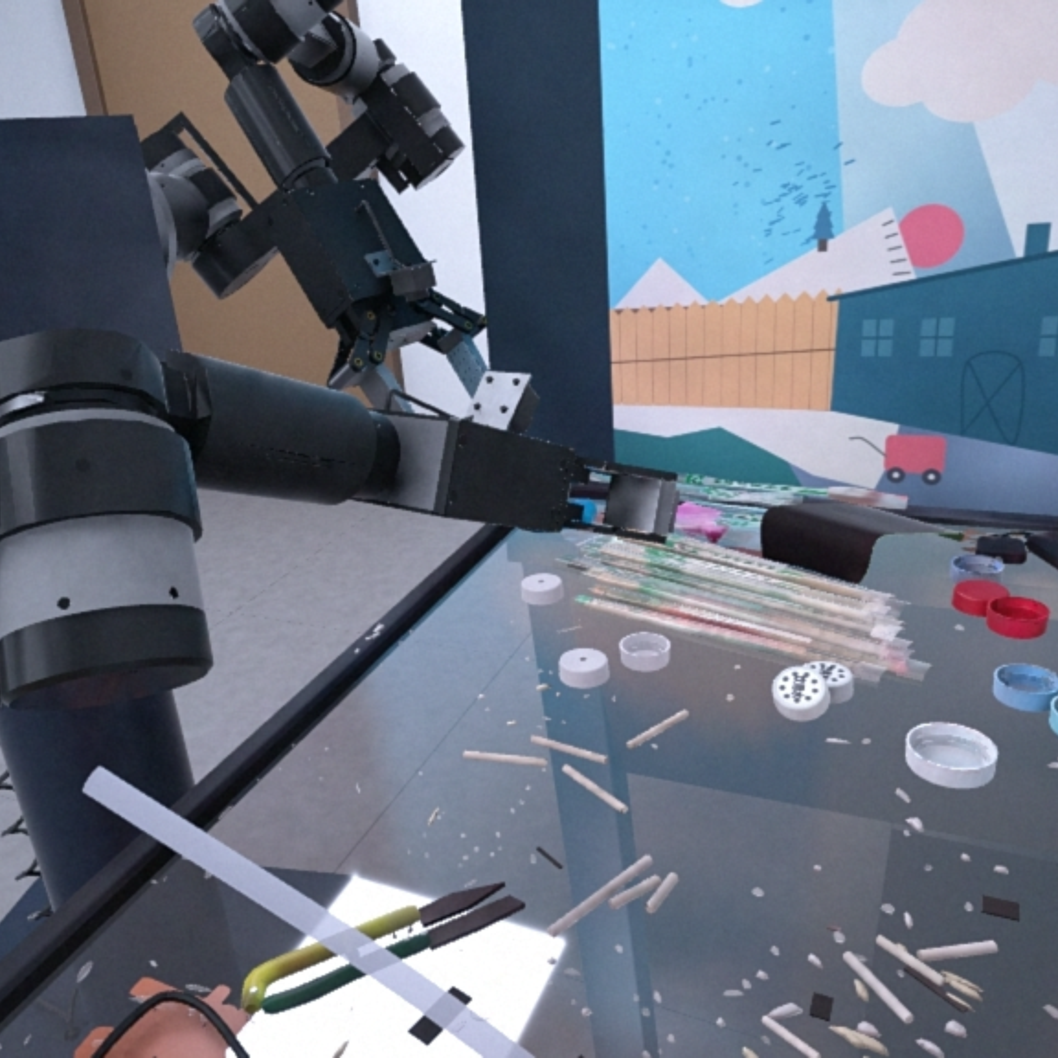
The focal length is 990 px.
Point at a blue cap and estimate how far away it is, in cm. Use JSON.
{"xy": [1040, 680], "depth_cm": 54.2}
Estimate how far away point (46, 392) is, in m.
0.28
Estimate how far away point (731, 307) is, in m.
0.80
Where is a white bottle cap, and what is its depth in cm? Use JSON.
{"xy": [647, 647], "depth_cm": 62.9}
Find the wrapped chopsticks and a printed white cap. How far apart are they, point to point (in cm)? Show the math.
Wrapped chopsticks: pixel (709, 575), depth ≈ 68.0 cm
Printed white cap: pixel (805, 695), depth ≈ 53.8 cm
Difference across the image ≈ 5.9 cm
Depth difference = 68.0 − 53.8 = 14.2 cm
Straight-line distance = √(difference across the image² + depth difference²) = √(5.9² + 14.2²) = 15.4 cm
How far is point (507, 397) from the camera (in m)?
0.48
